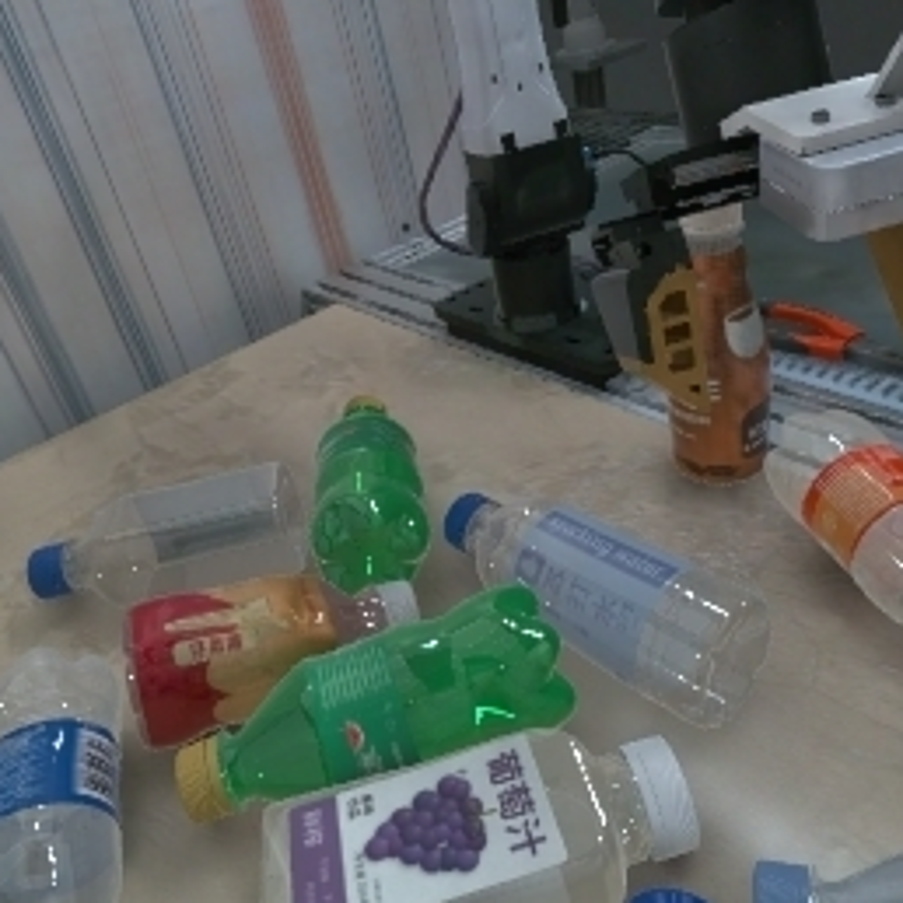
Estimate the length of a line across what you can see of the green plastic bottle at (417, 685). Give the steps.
Physical size ≈ 14.7 cm
Edges: (206, 742), (563, 647)
Size in the image = √((563 - 206)² + (742 - 647)²) = 369 px
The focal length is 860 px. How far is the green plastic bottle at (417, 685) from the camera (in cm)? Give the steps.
Depth = focal length × physical size / size in the image = 860 × 14.7 / 369 = 34.3 cm
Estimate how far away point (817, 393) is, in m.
0.55
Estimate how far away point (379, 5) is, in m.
0.87
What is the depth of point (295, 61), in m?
0.83
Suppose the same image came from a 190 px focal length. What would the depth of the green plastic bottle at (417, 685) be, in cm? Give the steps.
Depth = focal length × physical size / size in the image = 190 × 14.7 / 369 = 7.6 cm
